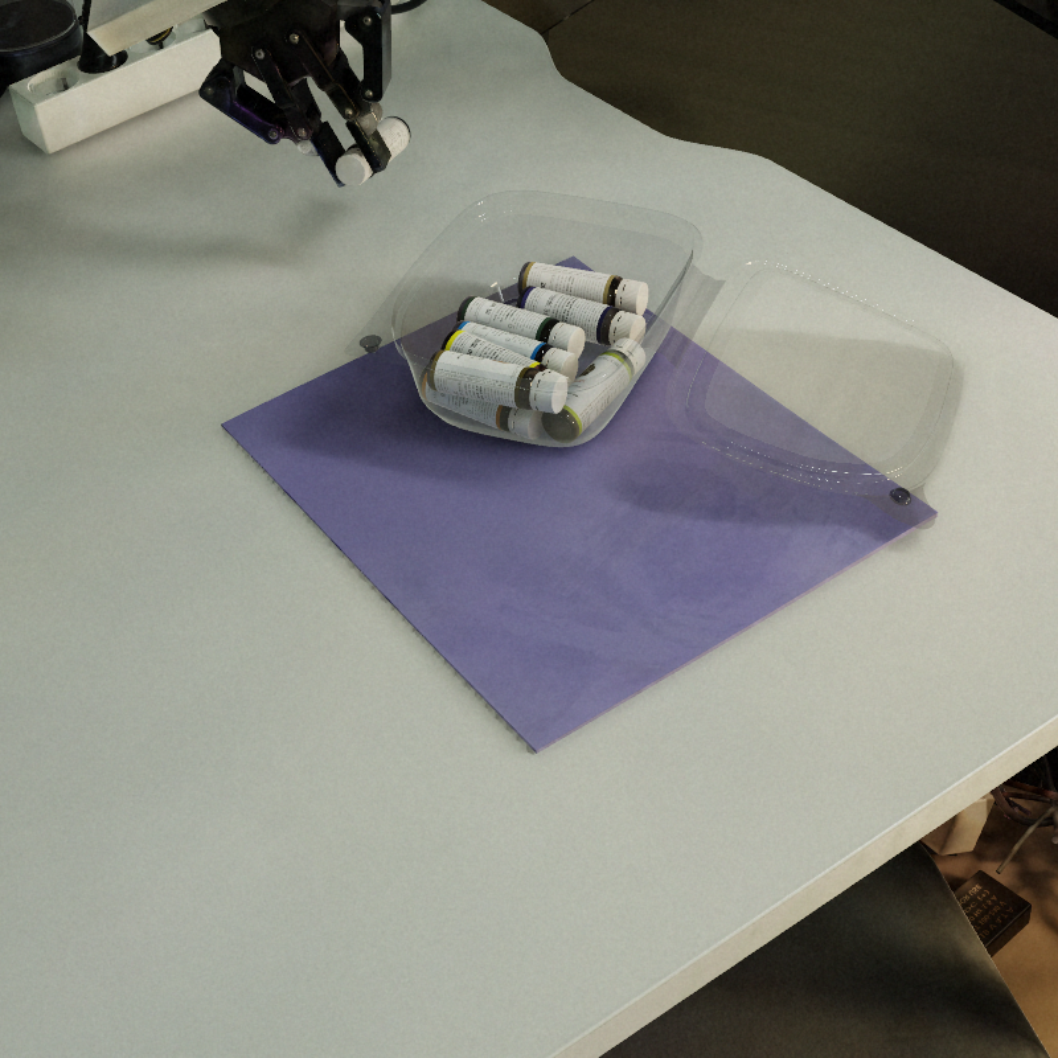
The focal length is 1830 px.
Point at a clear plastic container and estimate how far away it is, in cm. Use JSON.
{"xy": [849, 417], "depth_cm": 98.1}
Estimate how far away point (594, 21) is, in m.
3.024
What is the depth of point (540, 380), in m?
0.999
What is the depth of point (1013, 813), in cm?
164.7
